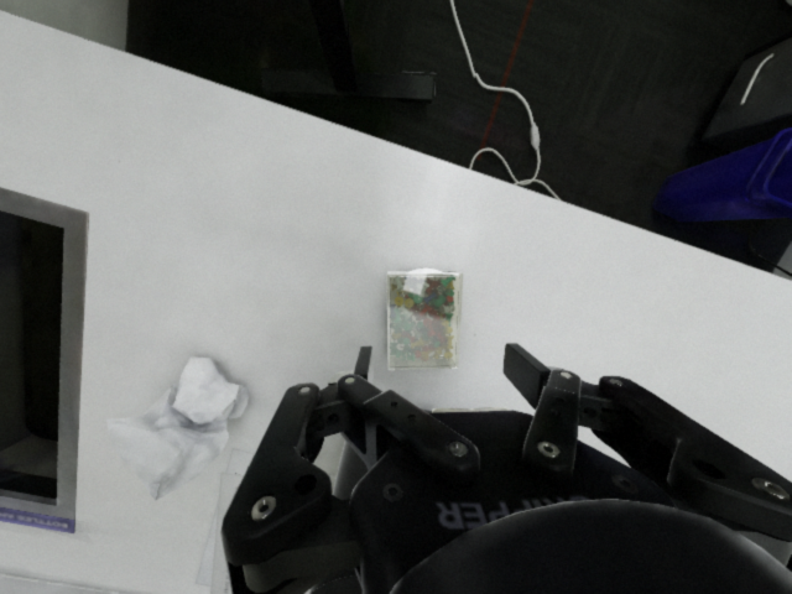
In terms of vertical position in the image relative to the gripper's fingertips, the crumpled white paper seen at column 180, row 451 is further down.
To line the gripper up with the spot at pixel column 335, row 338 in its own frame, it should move 8.6 cm left and 2.3 cm down.
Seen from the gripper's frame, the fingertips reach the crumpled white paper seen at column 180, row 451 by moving 19.9 cm left, 9.0 cm down and 1.1 cm forward.
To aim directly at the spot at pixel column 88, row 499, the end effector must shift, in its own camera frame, down.
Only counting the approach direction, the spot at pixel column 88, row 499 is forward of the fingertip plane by 7.5 cm.
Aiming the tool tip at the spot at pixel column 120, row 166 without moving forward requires 26.1 cm left and 13.6 cm up.
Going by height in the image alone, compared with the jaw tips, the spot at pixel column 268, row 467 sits lower.
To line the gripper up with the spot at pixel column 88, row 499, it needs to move 37.8 cm left.
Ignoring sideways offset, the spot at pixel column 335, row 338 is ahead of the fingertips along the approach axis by 7.9 cm.
